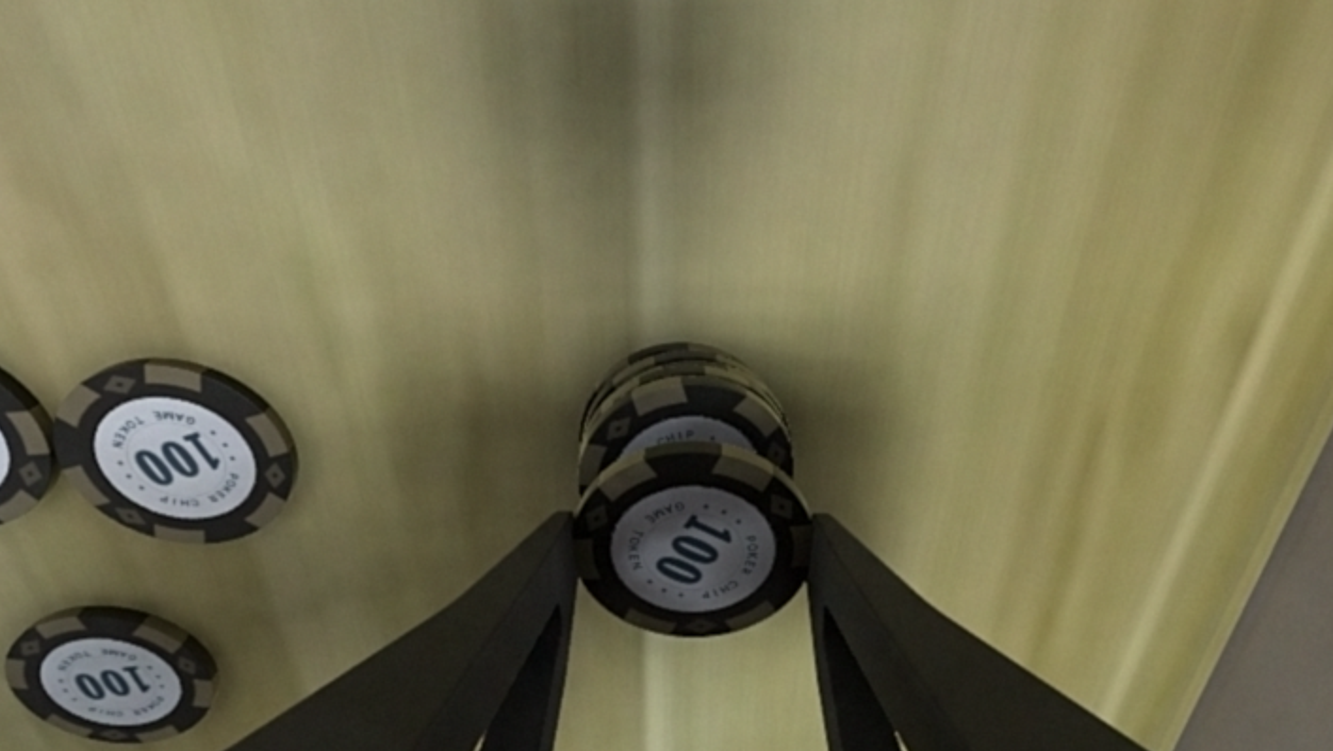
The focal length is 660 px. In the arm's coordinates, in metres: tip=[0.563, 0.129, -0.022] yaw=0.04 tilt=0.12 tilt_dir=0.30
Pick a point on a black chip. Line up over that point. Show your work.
Black chip: at (117, 682)
Going straight down, the gripper lands at: (685, 494)
Offset right in the picture ~ -0.124 m
Offset up in the picture ~ -0.052 m
Picture right, in the arm's axes = (cos(yaw), sin(yaw)) = (cos(0.04), sin(0.04)) = (0.999, 0.040)
Picture up, in the arm's axes = (-sin(yaw), cos(yaw)) = (-0.040, 0.999)
Move = offset right * picture right + offset up * picture up = -0.124 * (0.999, 0.040) + (-0.052) * (-0.040, 0.999) = (-0.122, -0.057) m
Target = tip + move = (0.563, 0.129) + (-0.122, -0.057) = (0.441, 0.072) m
Distance to move = sqrt((-0.122)**2 + (-0.057)**2) = 0.135 m
Already lined up (within 0.02 m)? 0.135 >= 0.02, so no
